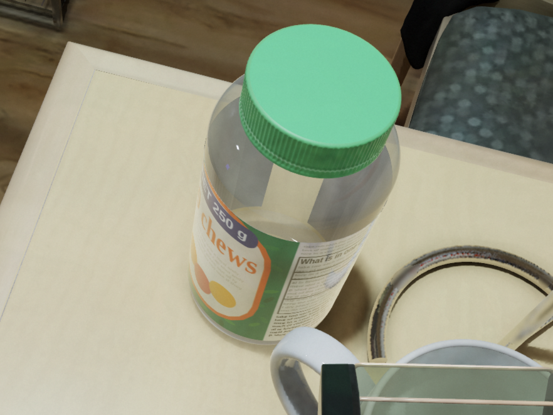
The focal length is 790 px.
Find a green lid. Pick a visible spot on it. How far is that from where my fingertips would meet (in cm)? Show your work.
Where the fingertips would meet: at (445, 406), depth ≈ 17.0 cm
Green lid: at (322, 75), depth ≈ 29.0 cm
Ahead = object depth - fingertip depth = 29.0 - 17.0 = 12.0 cm
Right of the fingertips ≈ -2.1 cm
Down from the fingertips ≈ -10.5 cm
Distance = √(ahead² + right² + down²) = √(12.0² + (-2.1)² + (-10.5)²) = 16.1 cm
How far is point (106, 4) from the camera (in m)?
1.533
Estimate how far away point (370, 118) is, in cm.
28.4
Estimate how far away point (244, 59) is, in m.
1.532
